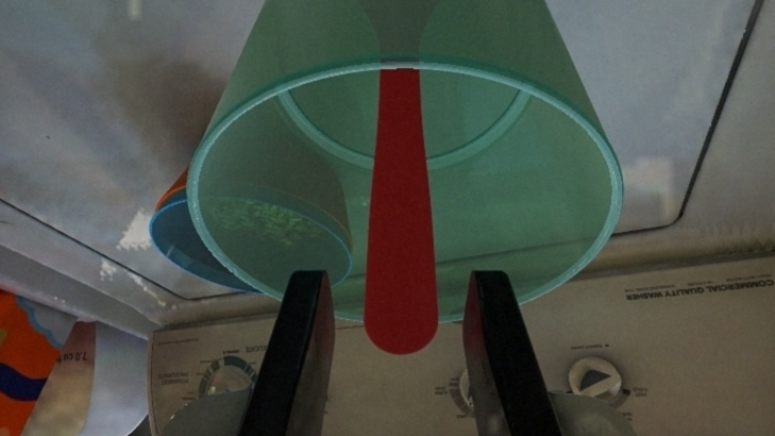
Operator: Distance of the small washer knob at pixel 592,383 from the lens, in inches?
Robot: Roughly 12.8 inches
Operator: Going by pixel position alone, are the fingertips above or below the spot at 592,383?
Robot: Above
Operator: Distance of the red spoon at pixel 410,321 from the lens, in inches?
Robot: Roughly 4.4 inches
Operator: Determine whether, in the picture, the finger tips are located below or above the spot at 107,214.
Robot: Below
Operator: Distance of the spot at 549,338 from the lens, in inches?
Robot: Roughly 13.9 inches
